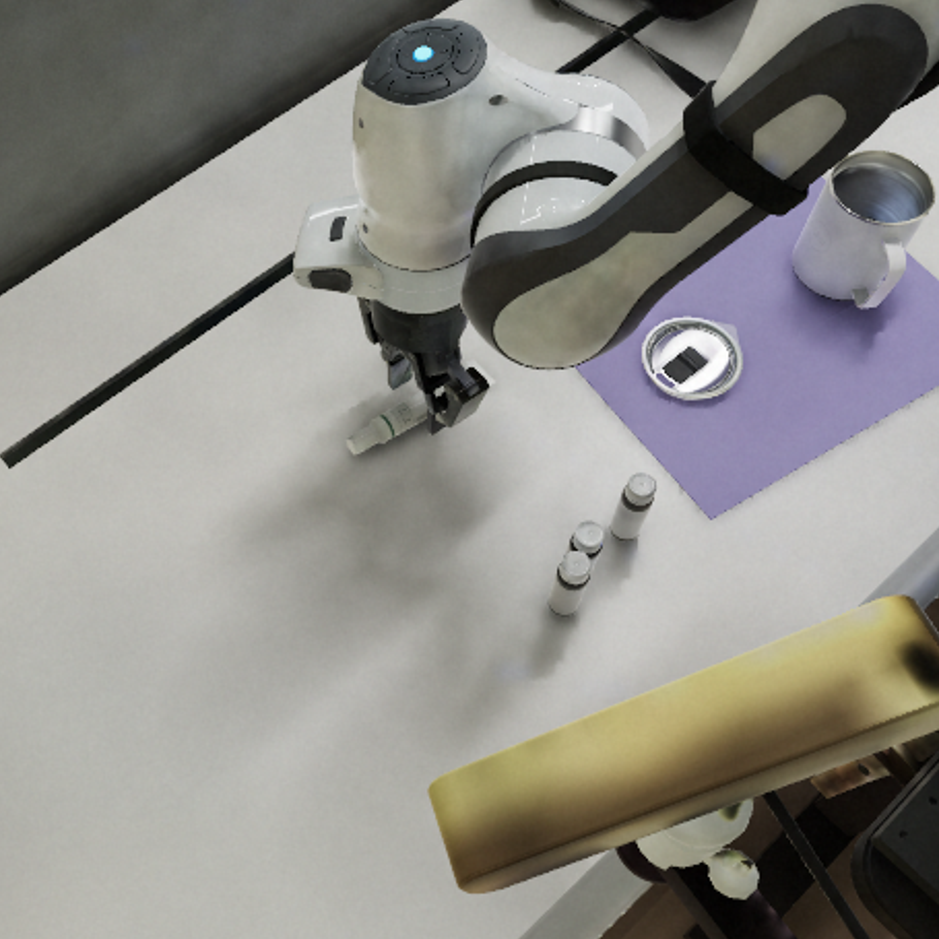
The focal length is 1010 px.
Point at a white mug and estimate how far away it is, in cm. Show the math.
Position in the image: (861, 256)
Edges: (815, 202), (905, 247)
Span in the image = sqrt((905 - 815)^2 + (247 - 202)^2) = 101 px
True span ≈ 8.3 cm
Depth = focal length * true span / span in the image = 1010 * 8.3 / 101 = 83.0 cm
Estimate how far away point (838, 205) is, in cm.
84.2
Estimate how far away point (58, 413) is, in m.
0.919
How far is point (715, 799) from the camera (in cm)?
32.8
